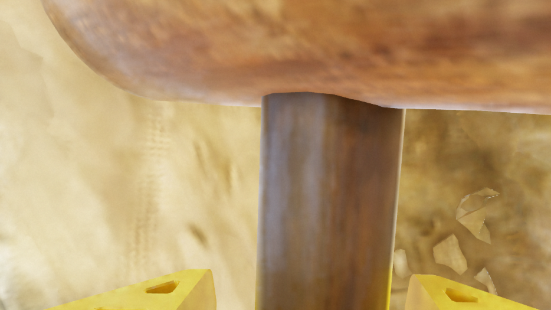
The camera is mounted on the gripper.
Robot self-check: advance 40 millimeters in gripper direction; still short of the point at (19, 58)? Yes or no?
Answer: no
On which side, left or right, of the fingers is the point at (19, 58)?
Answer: left
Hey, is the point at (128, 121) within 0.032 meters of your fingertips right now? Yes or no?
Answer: no
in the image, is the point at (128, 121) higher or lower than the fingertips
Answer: higher
